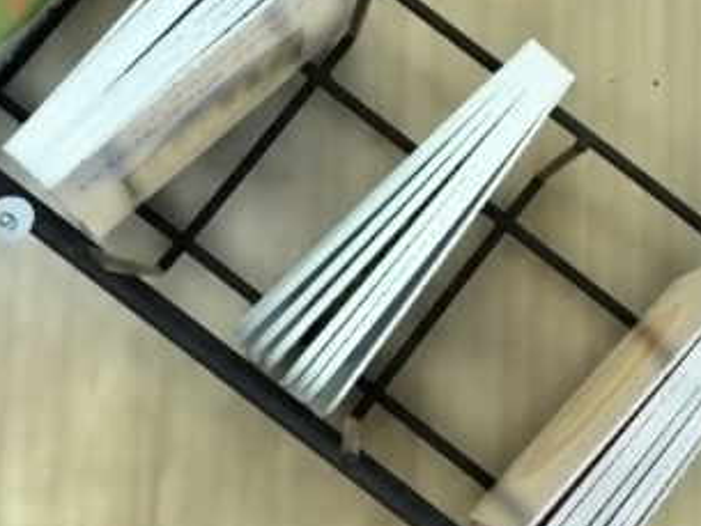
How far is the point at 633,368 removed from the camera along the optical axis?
33.7 cm

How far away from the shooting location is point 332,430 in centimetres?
34.4

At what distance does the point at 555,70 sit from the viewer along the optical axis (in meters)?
0.301

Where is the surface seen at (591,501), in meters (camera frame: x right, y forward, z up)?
(0.050, 0.294, -0.049)

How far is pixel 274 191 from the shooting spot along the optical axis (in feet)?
1.309

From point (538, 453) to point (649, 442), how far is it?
70 mm

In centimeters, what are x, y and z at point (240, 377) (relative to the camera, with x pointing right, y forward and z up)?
(-2.2, 28.5, -2.3)

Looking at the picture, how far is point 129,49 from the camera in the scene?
0.296m

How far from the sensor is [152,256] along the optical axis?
15.56 inches

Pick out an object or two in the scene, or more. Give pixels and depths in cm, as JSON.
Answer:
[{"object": "white book", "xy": [396, 283], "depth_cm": 29.5}]

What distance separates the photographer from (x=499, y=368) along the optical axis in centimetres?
39.9

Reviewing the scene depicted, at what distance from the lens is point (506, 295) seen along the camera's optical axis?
40.1 centimetres
